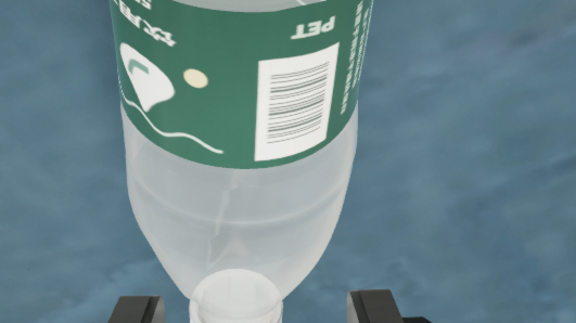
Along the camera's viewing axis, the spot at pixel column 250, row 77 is 20.4 centimeters out.
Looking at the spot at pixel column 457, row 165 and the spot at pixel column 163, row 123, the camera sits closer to the spot at pixel column 163, row 123.
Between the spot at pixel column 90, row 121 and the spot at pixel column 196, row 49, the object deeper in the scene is the spot at pixel column 90, row 121.
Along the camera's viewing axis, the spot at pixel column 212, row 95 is 20.8 centimeters out.
